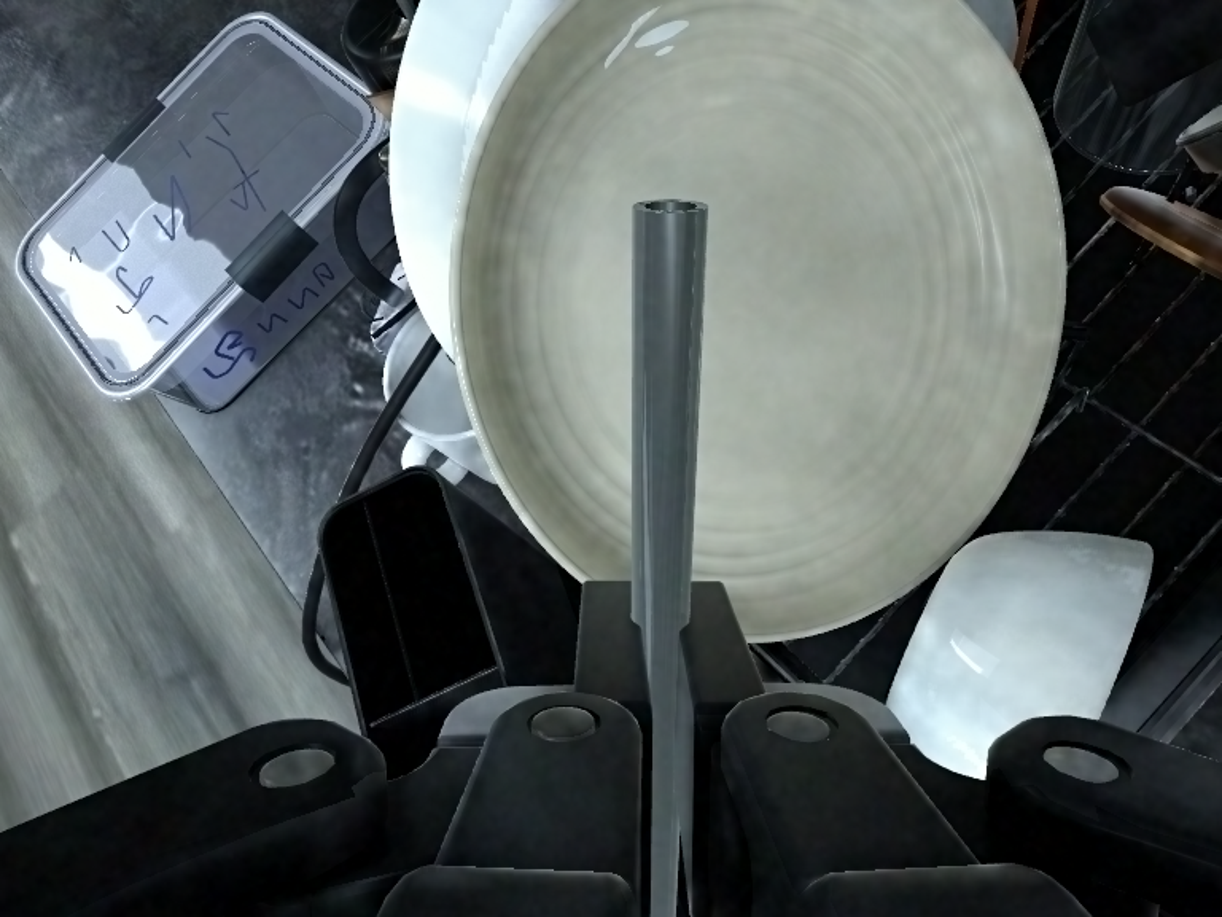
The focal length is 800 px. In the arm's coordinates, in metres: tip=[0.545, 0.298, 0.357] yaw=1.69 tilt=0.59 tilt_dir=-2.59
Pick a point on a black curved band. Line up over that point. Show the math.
Black curved band: pixel (365, 175)
Where the gripper would land: (799, 733)
Gap right in the picture ≈ -0.180 m
Gap up in the picture ≈ 0.258 m
Picture right, in the arm's axes = (cos(yaw), sin(yaw)) = (cos(1.69), sin(1.69)) = (-0.119, 0.993)
Picture up, in the arm's axes = (-sin(yaw), cos(yaw)) = (-0.993, -0.119)
Move = gap right × picture right + gap up × picture up = -0.180 × (-0.119, 0.993) + 0.258 × (-0.993, -0.119) = (-0.235, -0.209) m
Target = tip + move = (0.545, 0.298) + (-0.235, -0.209) = (0.310, 0.089) m
Length of the move = √((-0.235)² + (-0.209)²) = 0.314 m
Lined up before moving (within 0.02 m)? 0.314 ≥ 0.02, so no
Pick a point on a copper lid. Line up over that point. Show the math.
Copper lid: pixel (1165, 220)
Where the gripper would land: (799, 733)
Gap right in the picture ≈ 0.156 m
Gap up in the picture ≈ 0.174 m
Picture right, in the arm's axes = (cos(yaw), sin(yaw)) = (cos(1.69), sin(1.69)) = (-0.119, 0.993)
Picture up, in the arm's axes = (-sin(yaw), cos(yaw)) = (-0.993, -0.119)
Move = gap right × picture right + gap up × picture up = 0.156 × (-0.119, 0.993) + 0.174 × (-0.993, -0.119) = (-0.191, 0.134) m
Target = tip + move = (0.545, 0.298) + (-0.191, 0.134) = (0.354, 0.432) m
Length of the move = √((-0.191)² + 0.134²) = 0.233 m
Lined up before moving (within 0.02 m)? 0.233 ≥ 0.02, so no
